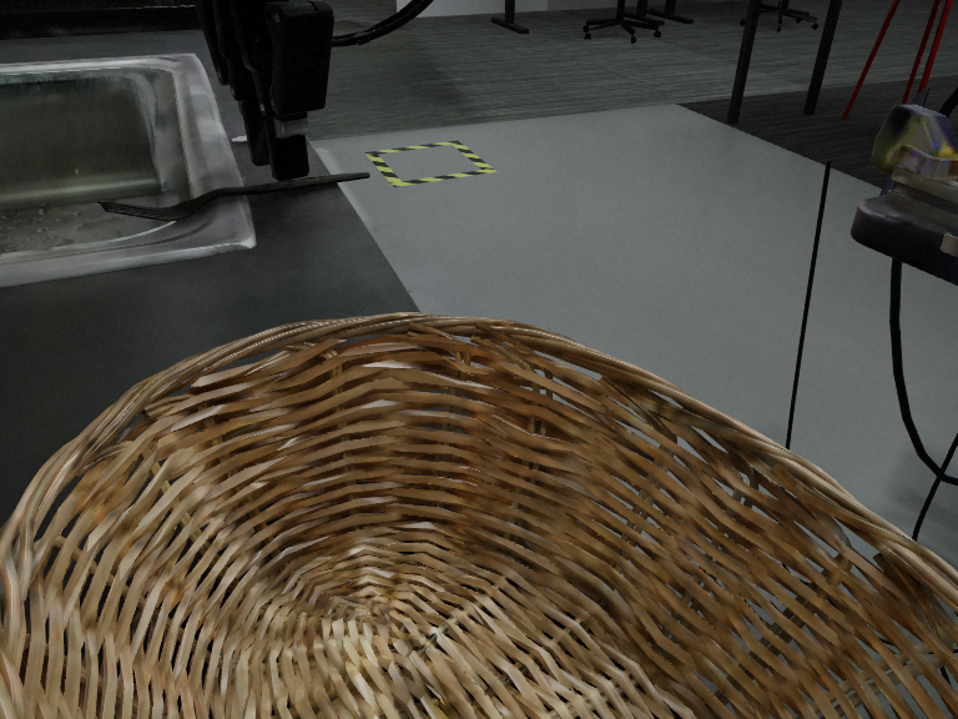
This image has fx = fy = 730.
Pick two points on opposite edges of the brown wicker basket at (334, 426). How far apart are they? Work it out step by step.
Actual span ≈ 17.7 cm
Opposite edges: (11, 515), (876, 515)
Span in the image = 876 − 11 = 865 px
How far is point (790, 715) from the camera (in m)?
0.15
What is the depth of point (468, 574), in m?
0.20
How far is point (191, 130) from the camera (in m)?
0.57
